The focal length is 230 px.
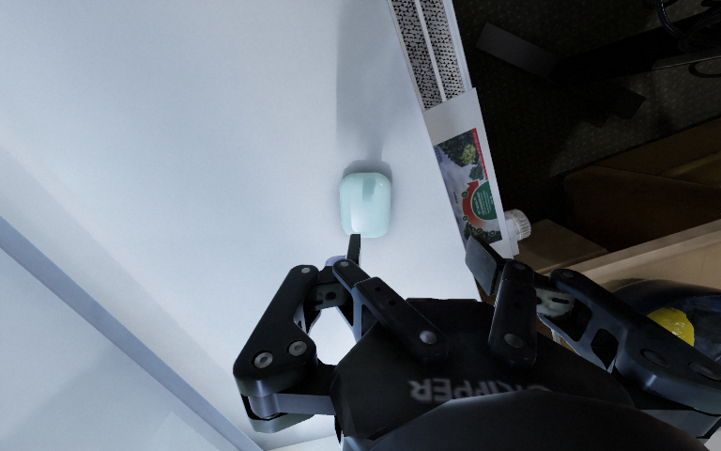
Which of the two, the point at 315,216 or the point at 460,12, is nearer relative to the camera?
the point at 315,216

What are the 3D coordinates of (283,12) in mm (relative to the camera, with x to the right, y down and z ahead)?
(-56, -153, 169)

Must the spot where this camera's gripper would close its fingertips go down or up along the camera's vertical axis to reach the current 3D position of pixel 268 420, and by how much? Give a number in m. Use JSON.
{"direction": "down", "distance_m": 0.048}

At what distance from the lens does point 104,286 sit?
0.899 ft

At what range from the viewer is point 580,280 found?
104 millimetres

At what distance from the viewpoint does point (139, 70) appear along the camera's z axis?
0.19 meters

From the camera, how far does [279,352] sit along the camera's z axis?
7.1 cm

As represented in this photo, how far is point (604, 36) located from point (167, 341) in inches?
55.47

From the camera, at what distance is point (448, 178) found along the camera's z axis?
1.233 feet

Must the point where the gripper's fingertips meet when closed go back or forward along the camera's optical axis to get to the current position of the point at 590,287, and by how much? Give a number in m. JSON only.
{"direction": "back", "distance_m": 0.071}

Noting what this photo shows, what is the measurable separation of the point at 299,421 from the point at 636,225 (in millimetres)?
1017

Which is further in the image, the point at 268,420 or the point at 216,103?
the point at 216,103

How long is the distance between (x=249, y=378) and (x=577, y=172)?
3.831 feet

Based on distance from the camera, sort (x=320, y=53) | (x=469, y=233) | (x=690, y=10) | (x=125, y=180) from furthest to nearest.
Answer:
(x=690, y=10)
(x=469, y=233)
(x=125, y=180)
(x=320, y=53)

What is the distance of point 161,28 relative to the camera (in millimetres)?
175

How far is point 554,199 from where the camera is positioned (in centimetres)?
100.6

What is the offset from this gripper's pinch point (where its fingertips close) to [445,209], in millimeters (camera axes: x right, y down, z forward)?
(44, -27, 53)

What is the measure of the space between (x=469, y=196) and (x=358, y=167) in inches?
9.96

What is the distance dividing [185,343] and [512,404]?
392 millimetres

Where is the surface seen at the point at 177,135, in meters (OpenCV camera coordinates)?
(-0.159, -0.078, 0.205)

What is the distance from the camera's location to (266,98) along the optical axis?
0.19m

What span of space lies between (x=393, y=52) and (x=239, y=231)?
0.21m

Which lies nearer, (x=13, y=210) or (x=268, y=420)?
(x=268, y=420)

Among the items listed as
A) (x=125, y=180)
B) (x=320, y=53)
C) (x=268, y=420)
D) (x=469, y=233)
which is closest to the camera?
(x=268, y=420)

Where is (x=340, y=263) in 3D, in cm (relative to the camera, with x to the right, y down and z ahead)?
(-1.0, 1.9, 11.7)

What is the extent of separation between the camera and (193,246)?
24.9 cm

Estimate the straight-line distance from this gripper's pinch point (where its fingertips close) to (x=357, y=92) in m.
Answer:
0.12
